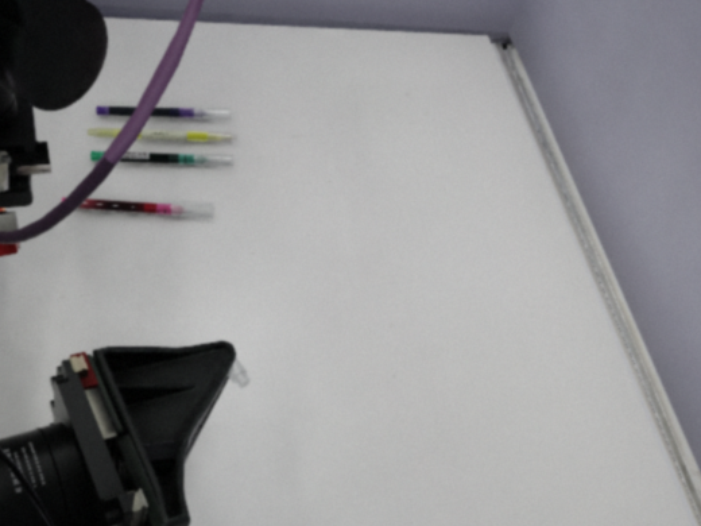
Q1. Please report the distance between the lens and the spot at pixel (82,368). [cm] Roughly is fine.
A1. approximately 34 centimetres

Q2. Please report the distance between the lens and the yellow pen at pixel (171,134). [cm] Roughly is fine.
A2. approximately 75 centimetres

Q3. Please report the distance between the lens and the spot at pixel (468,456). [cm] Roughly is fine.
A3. approximately 57 centimetres

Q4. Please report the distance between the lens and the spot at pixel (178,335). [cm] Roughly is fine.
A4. approximately 60 centimetres

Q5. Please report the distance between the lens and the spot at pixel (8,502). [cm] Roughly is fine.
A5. approximately 29 centimetres

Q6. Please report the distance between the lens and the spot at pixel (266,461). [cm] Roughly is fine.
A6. approximately 54 centimetres

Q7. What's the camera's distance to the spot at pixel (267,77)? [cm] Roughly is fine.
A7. approximately 85 centimetres

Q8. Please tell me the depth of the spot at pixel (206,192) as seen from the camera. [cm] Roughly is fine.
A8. approximately 72 centimetres

